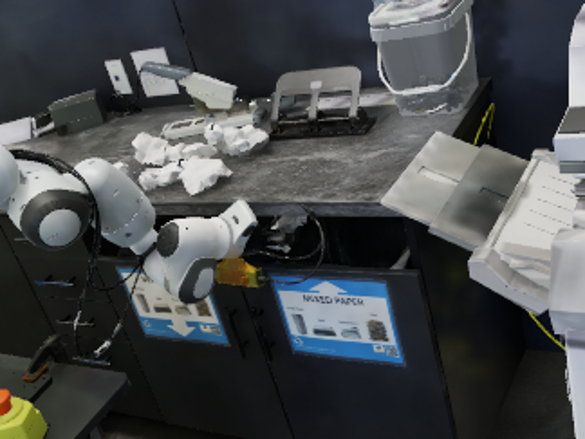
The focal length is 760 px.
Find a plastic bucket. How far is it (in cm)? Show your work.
Pixel: (446, 73)
Opposite edges: (422, 18), (443, 113)
Span in the image = √((443 - 422)² + (113 - 18)²) = 97 px
Real span ≈ 22.8 cm
Distance = focal length · real span / span in the image = 760 · 22.8 / 97 = 178.6 cm
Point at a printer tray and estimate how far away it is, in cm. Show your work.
Pixel: (419, 186)
Opposite edges: (410, 162), (453, 191)
Span in the image = √((453 - 410)² + (191 - 162)²) = 52 px
Real span ≈ 9.8 cm
Distance = focal length · real span / span in the image = 760 · 9.8 / 52 = 143.2 cm
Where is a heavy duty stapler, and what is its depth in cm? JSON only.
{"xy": [204, 102], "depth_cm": 208.5}
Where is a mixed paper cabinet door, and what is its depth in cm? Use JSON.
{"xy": [343, 353], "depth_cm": 176.6}
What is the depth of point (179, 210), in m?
1.751
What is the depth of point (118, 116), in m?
2.467
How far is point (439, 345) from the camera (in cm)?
165.7
